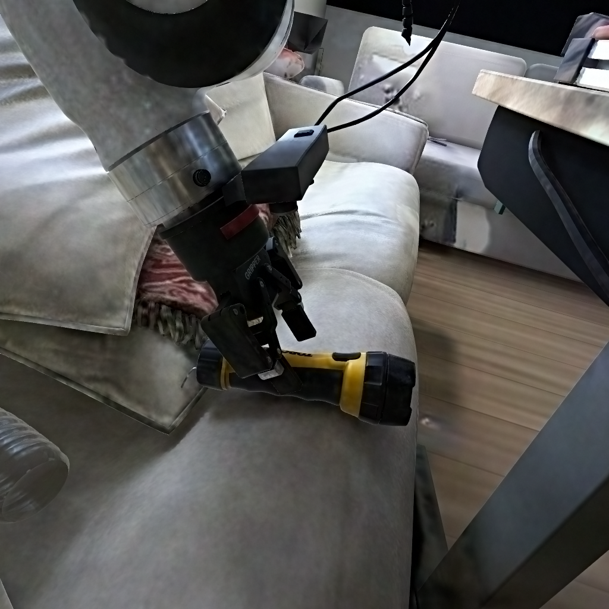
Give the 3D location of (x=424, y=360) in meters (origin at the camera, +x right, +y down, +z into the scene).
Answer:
(0.363, 0.170, 1.244)

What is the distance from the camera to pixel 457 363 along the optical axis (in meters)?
1.267

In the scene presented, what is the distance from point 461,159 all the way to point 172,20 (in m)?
1.903

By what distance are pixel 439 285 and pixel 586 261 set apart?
59.97 inches

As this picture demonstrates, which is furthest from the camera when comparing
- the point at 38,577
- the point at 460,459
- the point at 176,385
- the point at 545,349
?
the point at 545,349

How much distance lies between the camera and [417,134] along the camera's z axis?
4.696 ft

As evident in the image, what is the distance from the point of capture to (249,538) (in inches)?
11.20

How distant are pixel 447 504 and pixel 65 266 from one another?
0.831 metres

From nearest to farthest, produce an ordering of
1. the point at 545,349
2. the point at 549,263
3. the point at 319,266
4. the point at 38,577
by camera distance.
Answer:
the point at 38,577
the point at 319,266
the point at 545,349
the point at 549,263

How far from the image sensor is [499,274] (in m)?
1.905

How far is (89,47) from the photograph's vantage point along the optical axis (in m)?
0.241

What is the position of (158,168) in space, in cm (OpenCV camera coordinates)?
(-9.6, -9.0, 27.1)

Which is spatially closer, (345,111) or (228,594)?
(228,594)

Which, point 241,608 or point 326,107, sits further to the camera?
point 326,107

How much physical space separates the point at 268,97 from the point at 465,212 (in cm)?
96.6

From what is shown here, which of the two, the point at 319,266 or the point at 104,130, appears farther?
the point at 319,266

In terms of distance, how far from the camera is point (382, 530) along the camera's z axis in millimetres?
329

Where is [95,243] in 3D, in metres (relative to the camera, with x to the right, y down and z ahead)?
(-0.200, -0.058, 0.394)

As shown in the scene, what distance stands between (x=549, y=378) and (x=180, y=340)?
4.149 ft

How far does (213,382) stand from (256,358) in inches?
3.93

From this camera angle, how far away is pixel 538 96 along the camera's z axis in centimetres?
33.5

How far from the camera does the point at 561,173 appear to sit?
0.329m

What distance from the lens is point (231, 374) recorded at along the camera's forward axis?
38.4 centimetres
